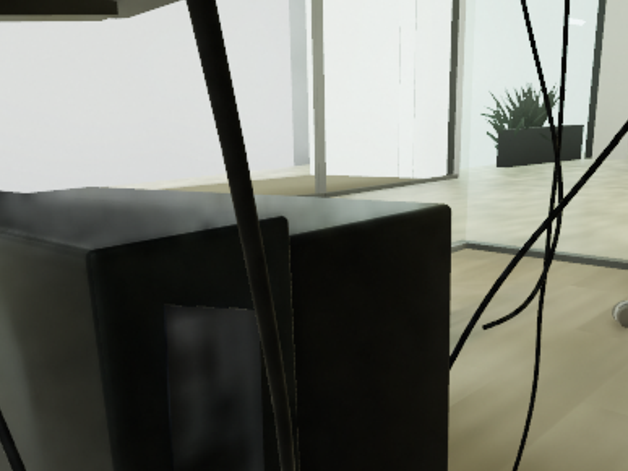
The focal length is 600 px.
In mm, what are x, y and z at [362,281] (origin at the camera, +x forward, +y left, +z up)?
(300, -23, -24)

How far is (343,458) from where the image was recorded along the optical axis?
30.3 cm

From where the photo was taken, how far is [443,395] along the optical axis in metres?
0.37

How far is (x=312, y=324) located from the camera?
27.6cm

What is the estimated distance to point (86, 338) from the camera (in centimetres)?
19.1

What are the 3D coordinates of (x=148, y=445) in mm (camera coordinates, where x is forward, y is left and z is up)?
(202, 58, -74)

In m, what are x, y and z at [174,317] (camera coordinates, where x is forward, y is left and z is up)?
(0.204, 0.049, -0.029)

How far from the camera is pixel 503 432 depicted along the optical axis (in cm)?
100.8

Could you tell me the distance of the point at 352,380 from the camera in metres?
0.30

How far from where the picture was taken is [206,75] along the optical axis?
0.269 feet

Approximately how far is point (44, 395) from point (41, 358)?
17 millimetres

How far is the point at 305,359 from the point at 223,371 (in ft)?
0.20

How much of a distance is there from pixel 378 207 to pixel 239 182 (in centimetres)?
26.3

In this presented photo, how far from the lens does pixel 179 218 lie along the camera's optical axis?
24.8 centimetres

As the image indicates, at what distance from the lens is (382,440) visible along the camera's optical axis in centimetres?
32.7
